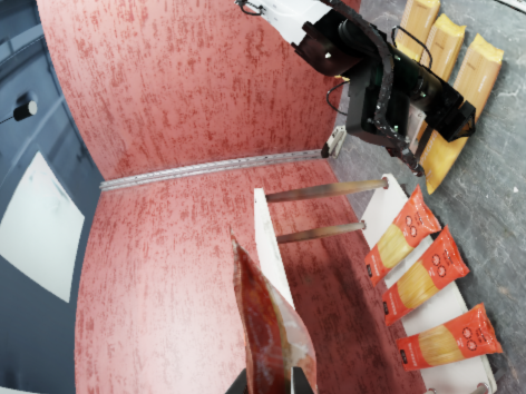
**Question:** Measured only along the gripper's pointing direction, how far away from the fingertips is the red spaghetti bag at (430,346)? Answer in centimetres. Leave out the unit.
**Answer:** 22.0

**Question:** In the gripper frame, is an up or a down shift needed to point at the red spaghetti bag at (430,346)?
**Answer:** down

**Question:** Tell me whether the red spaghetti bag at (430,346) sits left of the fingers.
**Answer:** no

